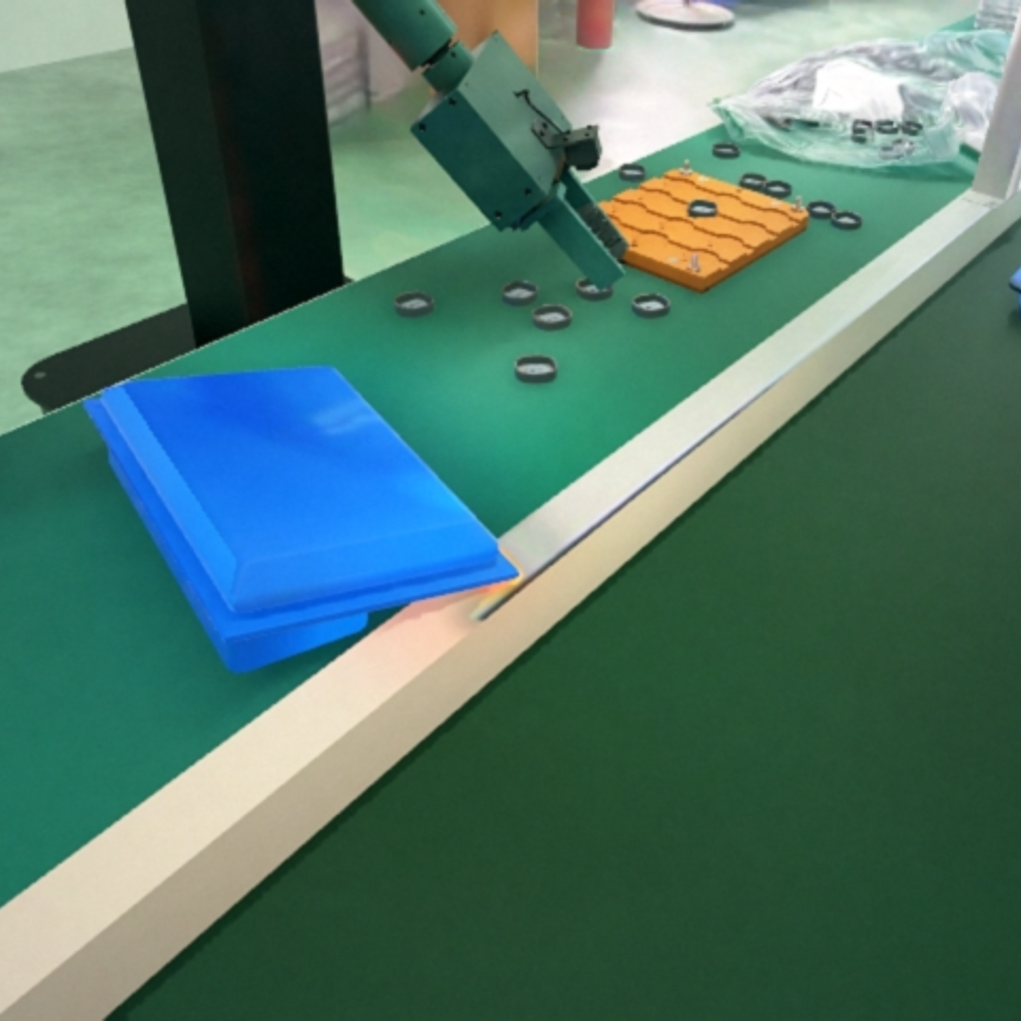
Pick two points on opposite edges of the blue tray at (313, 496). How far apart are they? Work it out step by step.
Real size ≈ 14.2 cm
Edge pixels: (168, 564), (396, 434)
Size in the image = √((396 - 168)² + (564 - 434)²) = 262 px
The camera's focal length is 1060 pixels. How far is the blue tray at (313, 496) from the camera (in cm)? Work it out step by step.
Depth = focal length · real size / size in the image = 1060 · 14.2 / 262 = 57.5 cm
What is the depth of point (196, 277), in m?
1.233
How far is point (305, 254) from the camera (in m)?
1.227
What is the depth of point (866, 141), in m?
1.158
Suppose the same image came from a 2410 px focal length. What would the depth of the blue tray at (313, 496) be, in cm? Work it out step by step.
Depth = focal length · real size / size in the image = 2410 · 14.2 / 262 = 130.6 cm
